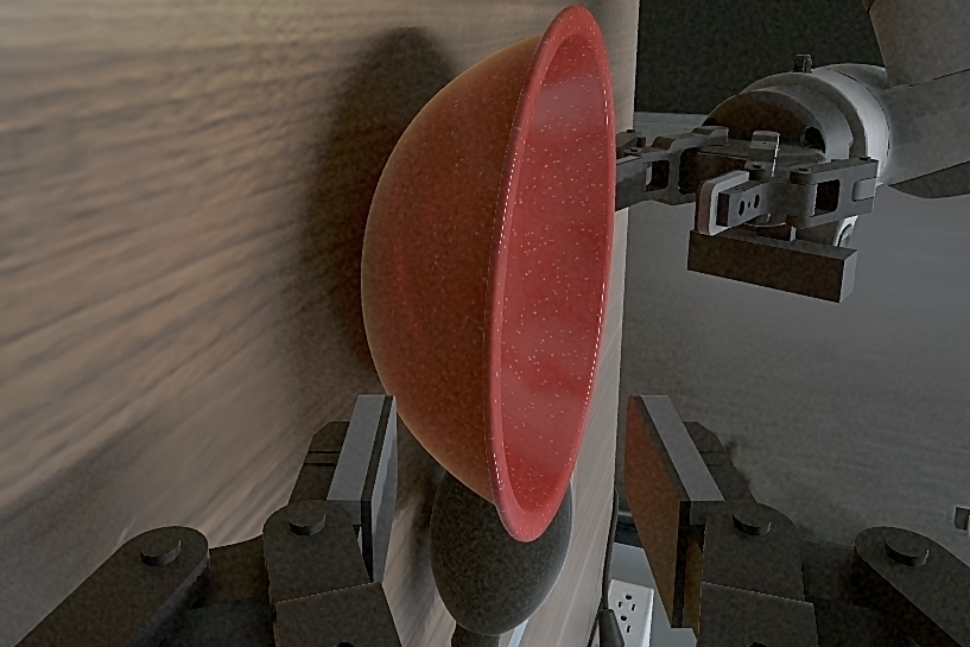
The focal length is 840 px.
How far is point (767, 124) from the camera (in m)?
0.445
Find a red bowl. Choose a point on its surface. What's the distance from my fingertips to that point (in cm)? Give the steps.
Where the fingertips would meet: pixel (512, 452), depth: about 15.7 cm
Red bowl: pixel (436, 286), depth: about 20.5 cm
Ahead = object depth - fingertip depth = 20.5 - 15.7 = 4.8 cm
Right of the fingertips: about -1.6 cm
Down from the fingertips: about -2.6 cm
Total distance = sqrt(ahead^2 + right^2 + down^2) = sqrt(4.8^2 + (-1.6)^2 + (-2.6)^2) = 5.7 cm
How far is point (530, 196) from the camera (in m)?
0.329
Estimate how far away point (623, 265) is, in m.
0.776
